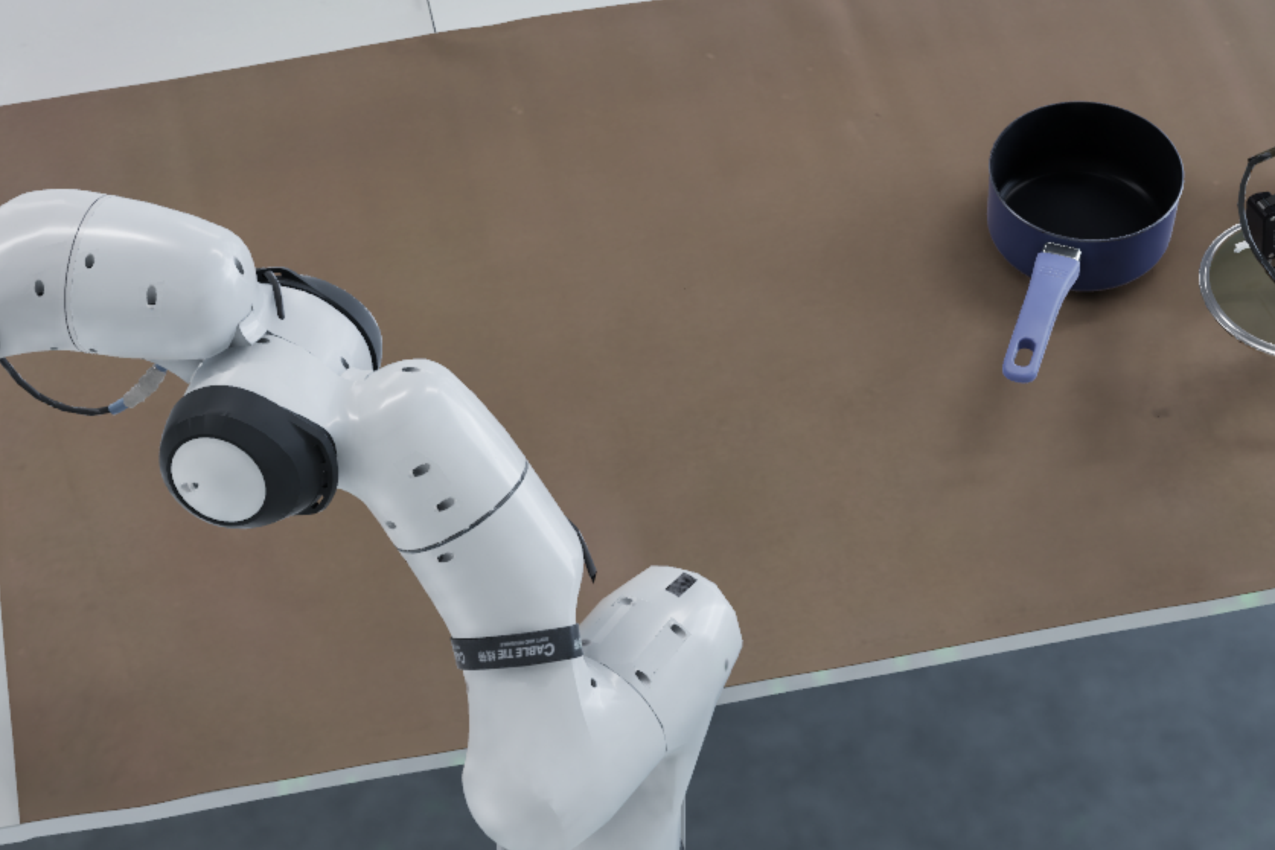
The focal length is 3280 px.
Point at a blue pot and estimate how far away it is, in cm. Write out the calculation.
Pixel: (1086, 227)
Opposite edges: (993, 242), (1168, 242)
Size in the image = 1168 − 993 = 175 px
Real size ≈ 15.4 cm
Depth = focal length × real size ÷ size in the image = 3280 × 15.4 ÷ 175 = 288.6 cm
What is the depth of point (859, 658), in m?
2.659
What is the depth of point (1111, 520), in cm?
274.7
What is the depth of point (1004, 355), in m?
2.862
